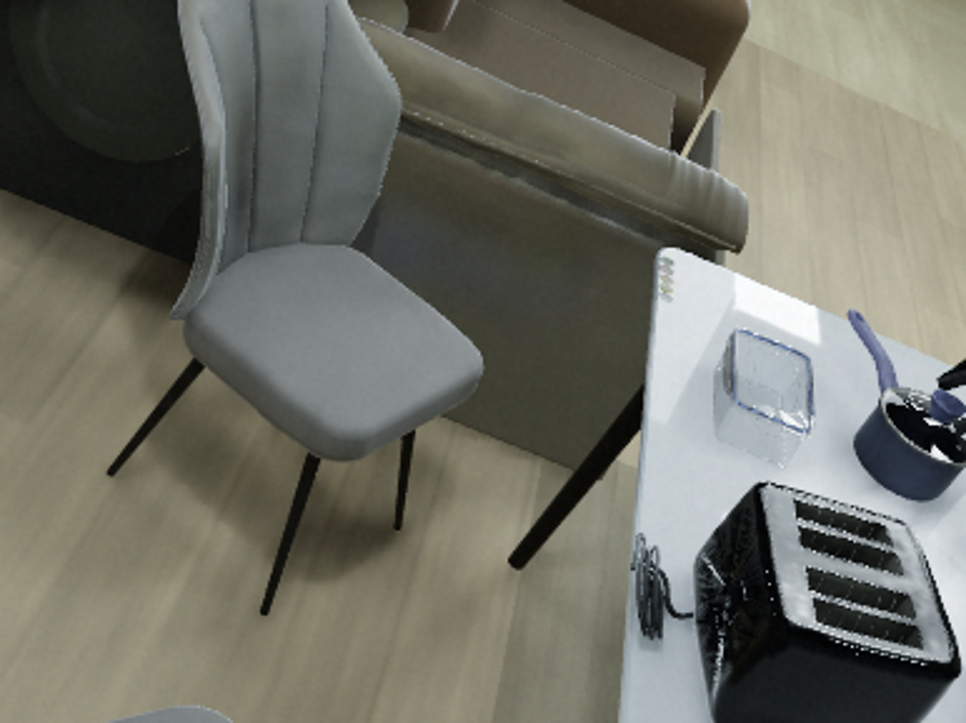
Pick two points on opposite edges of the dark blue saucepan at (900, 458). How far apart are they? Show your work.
Actual size ≈ 15.1 cm
Edges: (861, 425), (940, 493)
Apparent size = √((940 − 861)² + (493 − 425)²) = 104 px
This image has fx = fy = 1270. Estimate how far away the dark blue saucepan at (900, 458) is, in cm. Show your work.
Depth = focal length × actual size ÷ apparent size = 1270 × 15.1 ÷ 104 = 184.4 cm
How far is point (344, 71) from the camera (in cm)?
207.5
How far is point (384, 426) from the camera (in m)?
2.00
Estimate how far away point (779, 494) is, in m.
1.46
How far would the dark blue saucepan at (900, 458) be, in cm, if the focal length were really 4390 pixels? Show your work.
Depth = focal length × actual size ÷ apparent size = 4390 × 15.1 ÷ 104 = 637.4 cm
